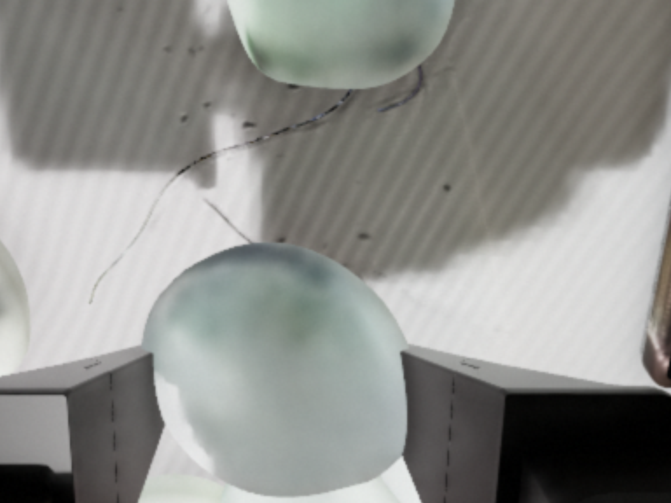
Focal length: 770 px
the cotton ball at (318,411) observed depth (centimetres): 15.7
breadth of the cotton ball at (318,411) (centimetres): 5.2
